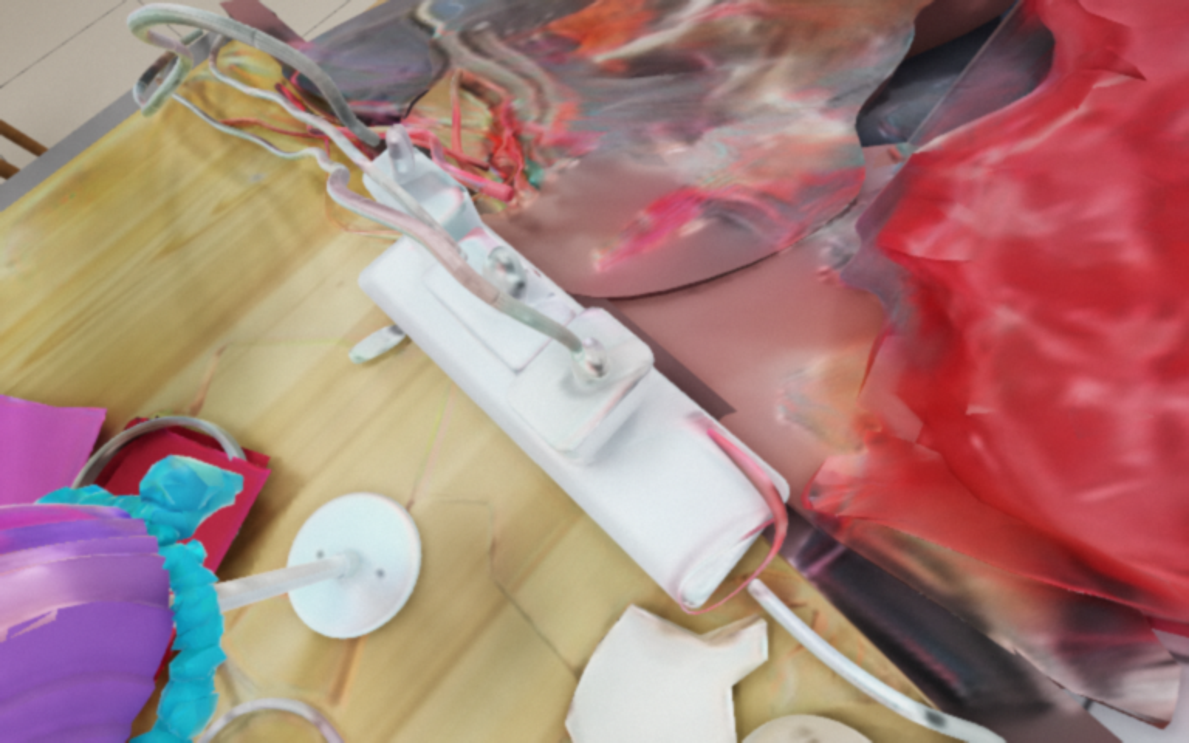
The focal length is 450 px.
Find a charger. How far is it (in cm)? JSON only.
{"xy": [562, 398], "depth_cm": 14.1}
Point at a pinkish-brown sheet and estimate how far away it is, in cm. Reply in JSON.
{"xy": [739, 328], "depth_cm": 22.5}
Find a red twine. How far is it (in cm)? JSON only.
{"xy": [497, 192], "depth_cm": 21.1}
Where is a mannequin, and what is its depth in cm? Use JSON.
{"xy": [95, 598], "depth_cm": 7.5}
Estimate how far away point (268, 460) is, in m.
0.221
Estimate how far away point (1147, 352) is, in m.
0.155
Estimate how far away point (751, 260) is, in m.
0.224
